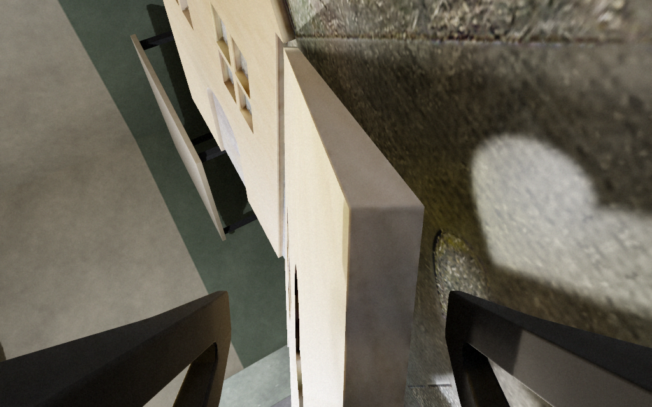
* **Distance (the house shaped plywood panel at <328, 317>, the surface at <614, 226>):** 178 mm.
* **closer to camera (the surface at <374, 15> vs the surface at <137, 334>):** The surface at <137, 334>.
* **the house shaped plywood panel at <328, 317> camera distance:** 128 mm.
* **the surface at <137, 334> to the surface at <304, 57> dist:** 342 mm.
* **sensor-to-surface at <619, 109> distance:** 201 mm.
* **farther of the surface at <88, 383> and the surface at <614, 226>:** The surface at <614, 226>.
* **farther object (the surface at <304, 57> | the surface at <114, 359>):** The surface at <304, 57>.
